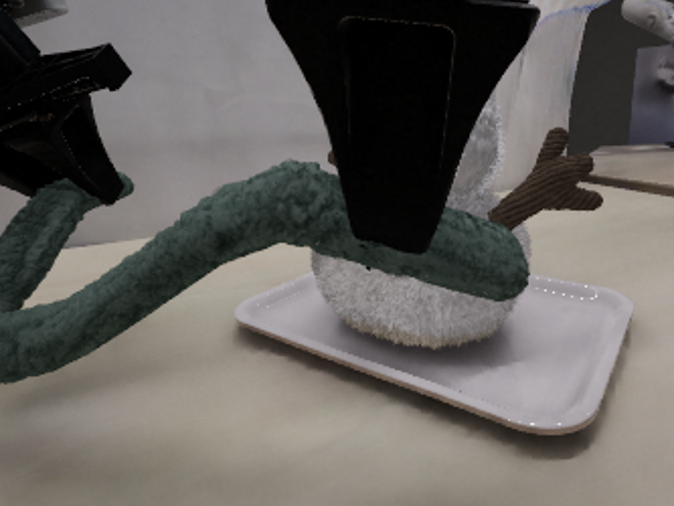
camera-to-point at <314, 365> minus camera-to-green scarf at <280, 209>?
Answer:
6.6 inches
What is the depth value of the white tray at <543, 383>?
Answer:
9.6 inches
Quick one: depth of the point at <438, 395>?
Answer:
9.3 inches
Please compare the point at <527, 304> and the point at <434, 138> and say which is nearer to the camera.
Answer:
the point at <434, 138>
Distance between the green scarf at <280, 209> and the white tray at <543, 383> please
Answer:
7.7 inches
